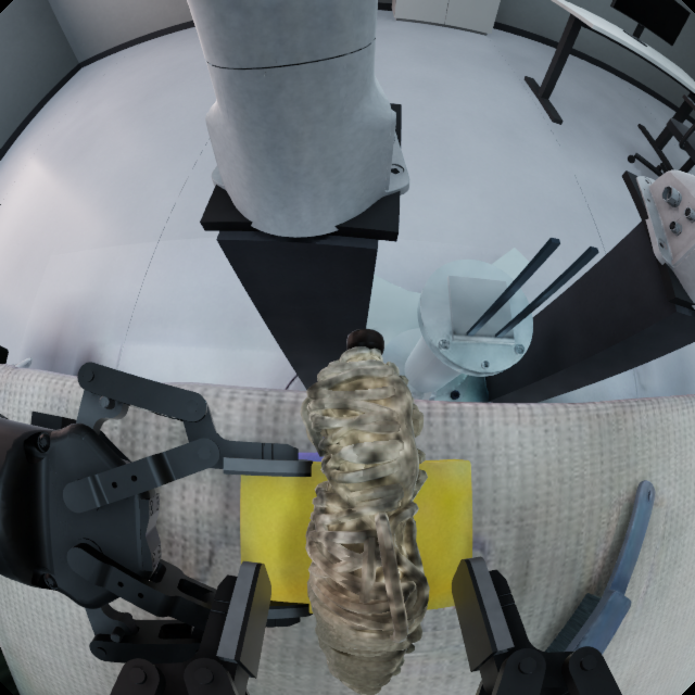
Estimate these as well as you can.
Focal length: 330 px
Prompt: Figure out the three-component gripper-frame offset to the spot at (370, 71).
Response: 0.9 centimeters right / 21.6 centimeters up / 14.7 centimeters forward.

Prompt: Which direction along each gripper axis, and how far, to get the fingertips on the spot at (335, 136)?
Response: 1.3 centimeters left / 17.1 centimeters up / 15.7 centimeters forward.

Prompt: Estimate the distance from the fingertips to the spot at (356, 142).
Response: Approximately 24.1 centimeters.

